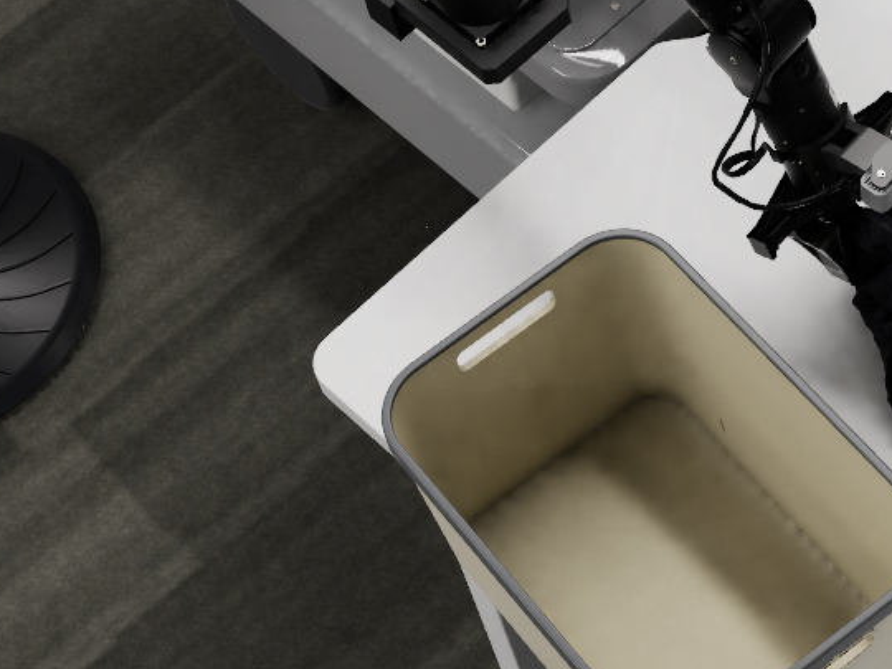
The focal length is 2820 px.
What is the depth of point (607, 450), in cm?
215.0
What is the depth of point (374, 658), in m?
2.913
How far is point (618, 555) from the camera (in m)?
2.099
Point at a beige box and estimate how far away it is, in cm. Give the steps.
Pixel: (663, 620)
Edge pixels: (525, 643), (820, 397)
Apparent size = √((820 − 525)² + (643 − 397)²) = 384 px
Actual size ≈ 27.2 cm
Depth = focal length × actual size ÷ apparent size = 2820 × 27.2 ÷ 384 = 199.8 cm
